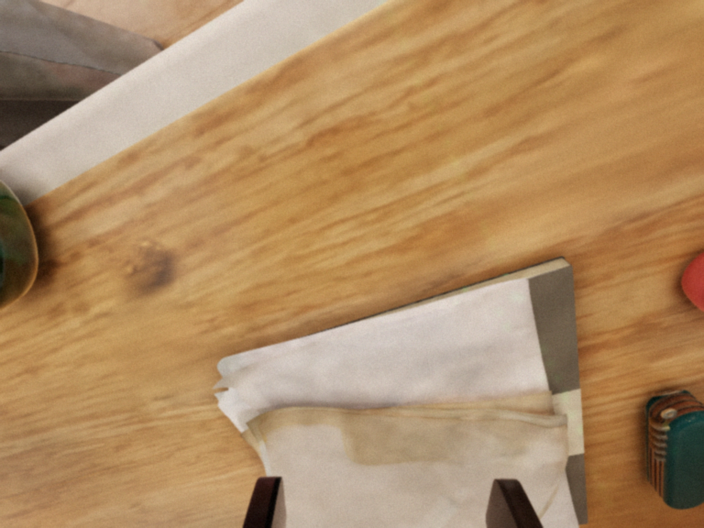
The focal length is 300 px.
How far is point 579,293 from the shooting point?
116 millimetres

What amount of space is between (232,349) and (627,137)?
0.161 m

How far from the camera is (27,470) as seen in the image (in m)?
0.184

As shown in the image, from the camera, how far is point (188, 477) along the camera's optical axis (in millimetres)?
186

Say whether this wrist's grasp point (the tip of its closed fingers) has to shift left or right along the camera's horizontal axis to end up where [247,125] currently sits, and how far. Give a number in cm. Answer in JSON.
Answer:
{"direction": "left", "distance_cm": 4.2}

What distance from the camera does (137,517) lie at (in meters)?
0.213

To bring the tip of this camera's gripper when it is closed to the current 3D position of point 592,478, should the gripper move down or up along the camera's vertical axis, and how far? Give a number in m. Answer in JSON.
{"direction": "down", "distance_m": 0.060}

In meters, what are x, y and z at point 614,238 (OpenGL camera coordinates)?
(0.092, 0.009, -0.105)

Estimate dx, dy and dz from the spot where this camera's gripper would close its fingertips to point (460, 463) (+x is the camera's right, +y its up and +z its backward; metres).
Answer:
(0.046, -0.034, -0.058)

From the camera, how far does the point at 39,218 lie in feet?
0.340

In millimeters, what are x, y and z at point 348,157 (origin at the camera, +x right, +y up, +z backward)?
(-1, 33, -93)

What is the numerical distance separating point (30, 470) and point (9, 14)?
1.639 ft

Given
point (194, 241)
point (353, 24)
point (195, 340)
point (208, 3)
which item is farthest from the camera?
point (208, 3)

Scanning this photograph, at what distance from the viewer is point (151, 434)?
165 mm

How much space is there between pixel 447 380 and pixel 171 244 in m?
0.123

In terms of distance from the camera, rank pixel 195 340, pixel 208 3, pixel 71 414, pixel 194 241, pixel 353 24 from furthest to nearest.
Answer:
pixel 208 3 → pixel 71 414 → pixel 195 340 → pixel 194 241 → pixel 353 24

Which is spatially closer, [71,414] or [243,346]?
[243,346]

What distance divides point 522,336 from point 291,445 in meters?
0.121

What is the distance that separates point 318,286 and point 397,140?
5.9cm

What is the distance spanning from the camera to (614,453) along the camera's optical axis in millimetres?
168

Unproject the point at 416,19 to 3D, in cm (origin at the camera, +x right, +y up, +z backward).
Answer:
(1.7, 6.2, -7.6)

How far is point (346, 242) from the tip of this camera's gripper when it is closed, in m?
0.080

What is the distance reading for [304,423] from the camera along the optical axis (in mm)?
142

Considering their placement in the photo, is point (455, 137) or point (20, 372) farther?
point (20, 372)

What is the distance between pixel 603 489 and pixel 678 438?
83 millimetres

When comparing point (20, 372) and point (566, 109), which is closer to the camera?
point (566, 109)

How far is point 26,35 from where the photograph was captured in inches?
14.62
